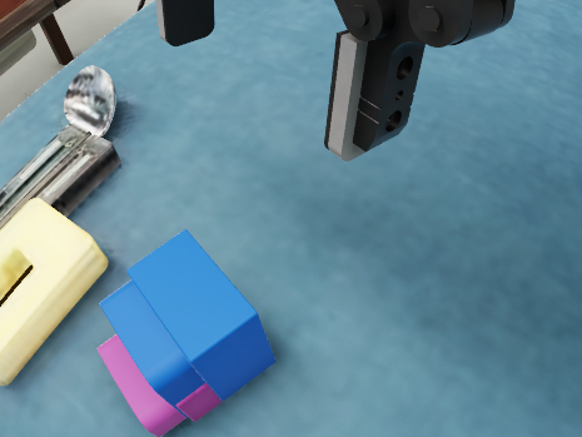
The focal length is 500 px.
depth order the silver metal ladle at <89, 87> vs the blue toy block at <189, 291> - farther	the silver metal ladle
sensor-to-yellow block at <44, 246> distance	0.290 meters
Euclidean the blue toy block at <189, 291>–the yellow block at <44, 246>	0.130 meters
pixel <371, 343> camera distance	0.265 meters
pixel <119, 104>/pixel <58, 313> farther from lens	pixel <119, 104>
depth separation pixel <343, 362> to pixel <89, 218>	0.084 meters
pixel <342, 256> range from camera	0.301 meters
